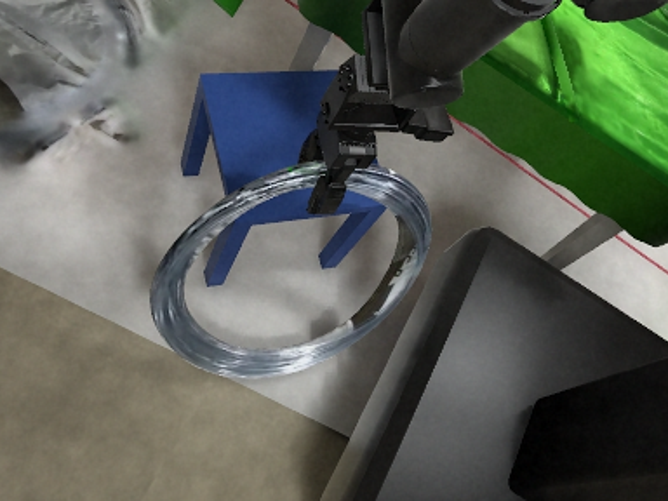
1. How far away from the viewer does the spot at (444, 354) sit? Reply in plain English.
The camera is 1085 mm from the spot at (444, 354).
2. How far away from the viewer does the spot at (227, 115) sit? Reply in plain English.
The camera is 1080 mm from the spot at (227, 115).
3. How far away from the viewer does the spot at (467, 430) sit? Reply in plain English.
The camera is 1047 mm from the spot at (467, 430).
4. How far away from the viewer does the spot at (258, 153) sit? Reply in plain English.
The camera is 1071 mm from the spot at (258, 153).
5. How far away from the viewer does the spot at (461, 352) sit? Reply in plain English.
The camera is 1096 mm from the spot at (461, 352).
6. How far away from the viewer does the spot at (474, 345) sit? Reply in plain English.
The camera is 1107 mm from the spot at (474, 345).
